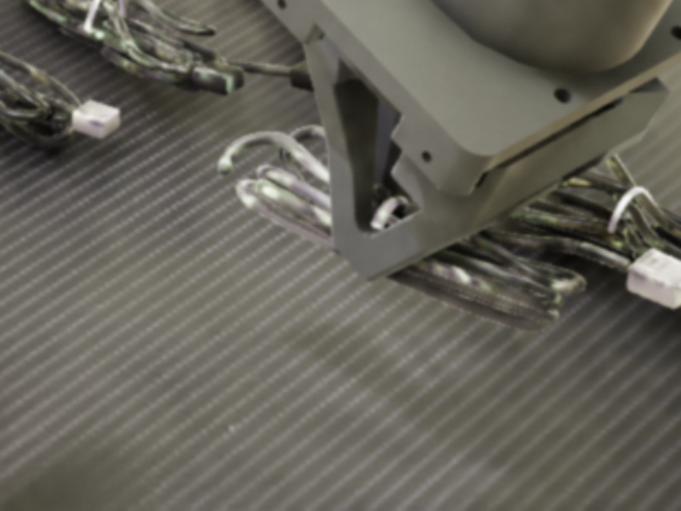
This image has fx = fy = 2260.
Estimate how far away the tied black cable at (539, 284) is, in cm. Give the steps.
Actual span ≈ 2.2 cm
Opposite edges: (534, 332), (545, 236)
Span in pixels = √((545 − 534)² + (332 − 236)²) = 97 px
Distance = focal length × actual span / span in pixels = 2260 × 2.2 / 97 = 51.3 cm
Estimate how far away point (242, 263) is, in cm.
64.0
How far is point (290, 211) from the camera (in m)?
0.560
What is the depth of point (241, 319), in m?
0.615
